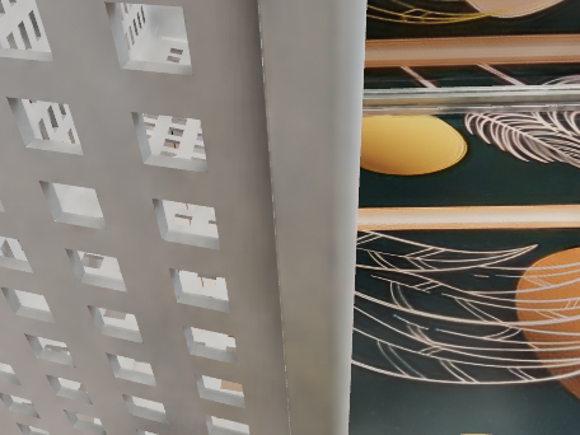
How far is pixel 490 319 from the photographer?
1.981 ft

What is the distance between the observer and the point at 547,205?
738mm

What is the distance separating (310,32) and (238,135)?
0.023 meters

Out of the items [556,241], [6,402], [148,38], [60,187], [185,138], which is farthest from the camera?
[556,241]

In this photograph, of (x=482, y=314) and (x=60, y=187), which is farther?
(x=482, y=314)

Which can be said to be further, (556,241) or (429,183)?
(429,183)

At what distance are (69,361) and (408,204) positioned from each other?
0.684 m

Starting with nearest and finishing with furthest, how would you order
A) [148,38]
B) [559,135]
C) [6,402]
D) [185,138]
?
[6,402]
[185,138]
[148,38]
[559,135]

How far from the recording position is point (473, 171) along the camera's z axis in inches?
31.47

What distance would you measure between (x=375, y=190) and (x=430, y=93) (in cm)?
22.9

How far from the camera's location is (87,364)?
0.092 m

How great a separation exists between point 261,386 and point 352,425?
471mm

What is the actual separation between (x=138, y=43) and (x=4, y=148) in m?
0.284

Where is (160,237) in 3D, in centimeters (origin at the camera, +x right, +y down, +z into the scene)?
(-1.5, 0.2, 6.8)

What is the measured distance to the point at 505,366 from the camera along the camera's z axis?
1.836 ft

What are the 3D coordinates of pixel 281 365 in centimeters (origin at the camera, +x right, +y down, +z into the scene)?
(-0.1, 1.9, 7.7)

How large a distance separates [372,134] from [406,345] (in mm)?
387

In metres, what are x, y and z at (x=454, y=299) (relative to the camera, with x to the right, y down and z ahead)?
(0.175, 0.087, 0.627)

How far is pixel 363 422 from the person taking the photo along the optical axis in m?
0.522

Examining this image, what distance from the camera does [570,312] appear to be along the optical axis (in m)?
0.607

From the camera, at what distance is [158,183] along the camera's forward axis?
2.47 inches

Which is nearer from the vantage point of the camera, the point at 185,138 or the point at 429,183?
the point at 185,138

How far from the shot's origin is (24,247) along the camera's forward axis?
0.077 m
